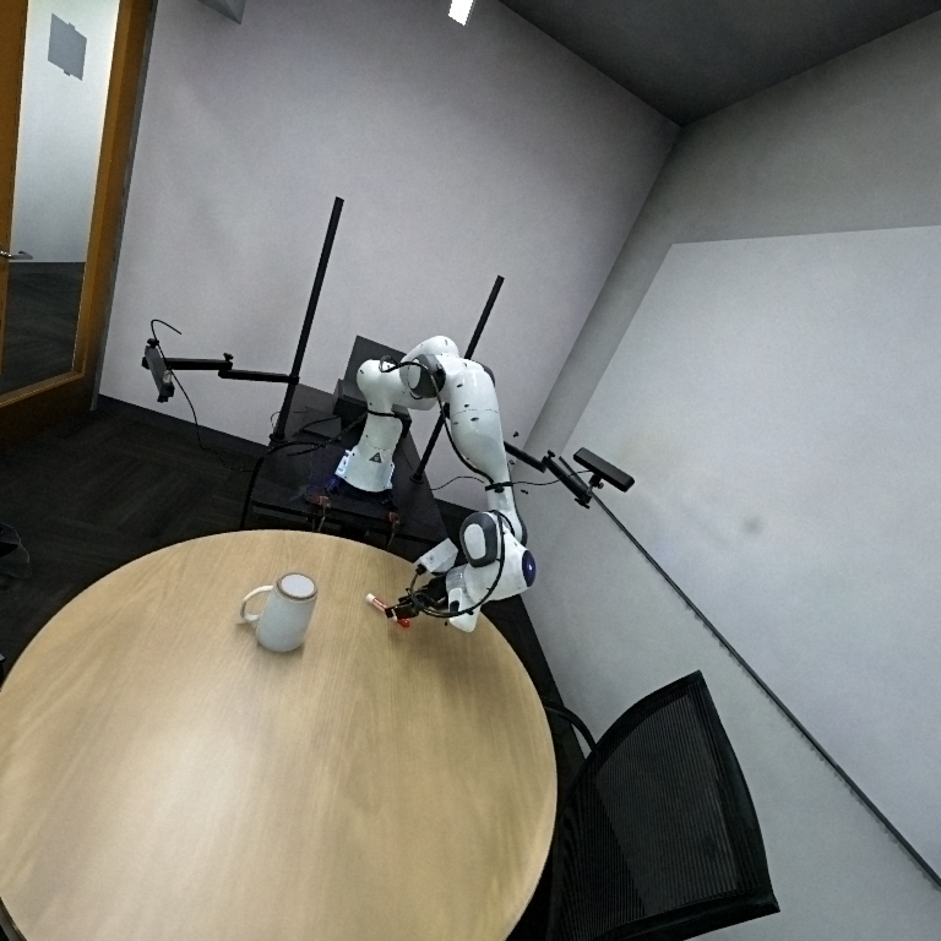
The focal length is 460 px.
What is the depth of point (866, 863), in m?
0.94
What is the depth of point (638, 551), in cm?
184.7
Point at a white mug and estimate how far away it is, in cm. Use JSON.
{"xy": [287, 608], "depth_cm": 81.9}
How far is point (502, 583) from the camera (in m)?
0.88
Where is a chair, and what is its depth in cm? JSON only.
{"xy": [637, 855], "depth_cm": 80.1}
